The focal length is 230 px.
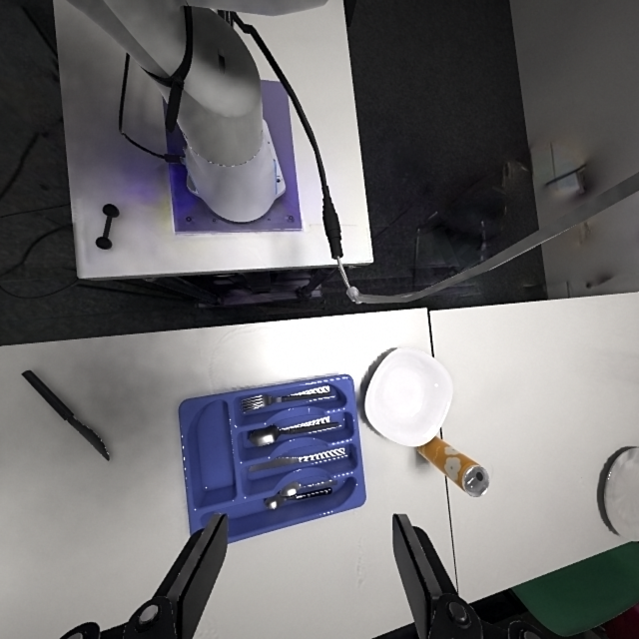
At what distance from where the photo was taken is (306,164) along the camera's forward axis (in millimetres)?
514

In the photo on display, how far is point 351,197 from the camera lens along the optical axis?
532mm

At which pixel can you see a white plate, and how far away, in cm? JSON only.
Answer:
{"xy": [420, 388], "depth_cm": 56.4}

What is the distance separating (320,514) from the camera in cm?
46.2

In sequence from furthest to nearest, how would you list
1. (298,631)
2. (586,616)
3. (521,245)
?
1. (586,616)
2. (298,631)
3. (521,245)

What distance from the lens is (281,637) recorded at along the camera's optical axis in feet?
1.58

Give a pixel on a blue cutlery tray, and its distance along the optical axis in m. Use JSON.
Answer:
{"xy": [218, 446], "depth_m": 0.472}

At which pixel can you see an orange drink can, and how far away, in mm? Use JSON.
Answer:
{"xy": [441, 459], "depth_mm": 473}

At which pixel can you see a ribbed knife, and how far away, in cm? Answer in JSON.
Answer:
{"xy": [284, 462], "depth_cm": 49.2}

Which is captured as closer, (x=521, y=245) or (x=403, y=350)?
(x=521, y=245)

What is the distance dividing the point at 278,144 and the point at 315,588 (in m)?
0.98

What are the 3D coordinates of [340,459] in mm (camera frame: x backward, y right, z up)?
(-516, 49, -319)

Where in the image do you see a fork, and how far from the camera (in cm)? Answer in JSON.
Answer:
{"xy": [266, 400], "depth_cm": 48.8}

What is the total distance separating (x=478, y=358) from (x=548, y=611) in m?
0.73

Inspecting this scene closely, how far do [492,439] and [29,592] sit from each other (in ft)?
3.32

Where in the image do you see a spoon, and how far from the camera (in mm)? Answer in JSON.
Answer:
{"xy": [264, 435], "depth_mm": 483}

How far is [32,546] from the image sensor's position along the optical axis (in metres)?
0.41

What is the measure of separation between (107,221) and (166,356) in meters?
0.28

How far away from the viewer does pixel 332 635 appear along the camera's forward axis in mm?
503

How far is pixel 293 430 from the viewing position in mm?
488

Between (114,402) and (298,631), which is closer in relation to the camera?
(114,402)

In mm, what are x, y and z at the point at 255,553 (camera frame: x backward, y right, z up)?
(-479, -136, -494)

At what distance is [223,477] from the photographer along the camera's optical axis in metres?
0.47
